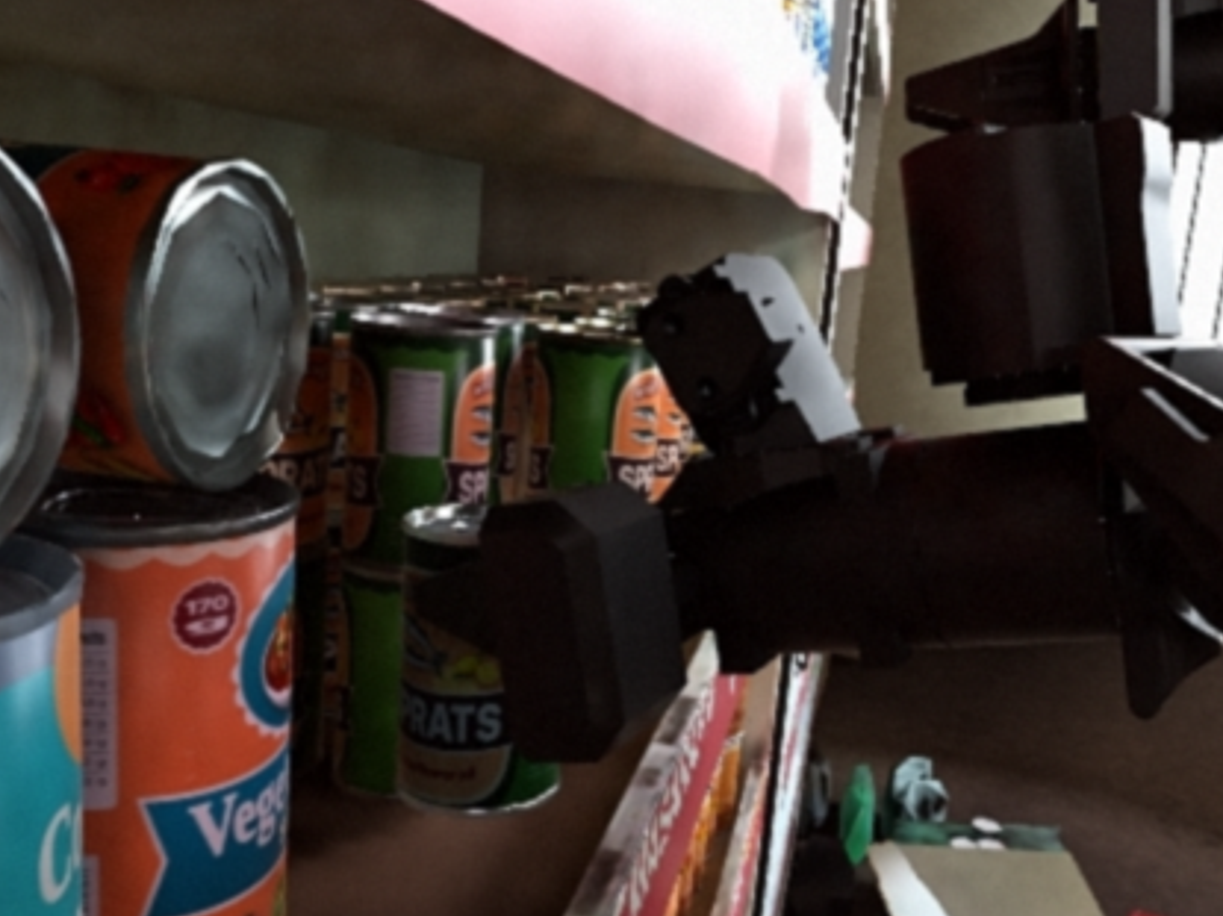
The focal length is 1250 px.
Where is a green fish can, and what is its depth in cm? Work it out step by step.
Location: (411, 384)
Opposite edges: (345, 441), (488, 446)
Size in pixels = √((488 − 345)² + (446 − 441)²) = 143 px
Real size ≈ 5.0 cm
Distance = focal length × real size ÷ size in pixels = 1250 × 5.0 ÷ 143 = 43.7 cm
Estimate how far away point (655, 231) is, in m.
1.083
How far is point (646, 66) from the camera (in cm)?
25.9
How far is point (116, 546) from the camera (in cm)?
17.6
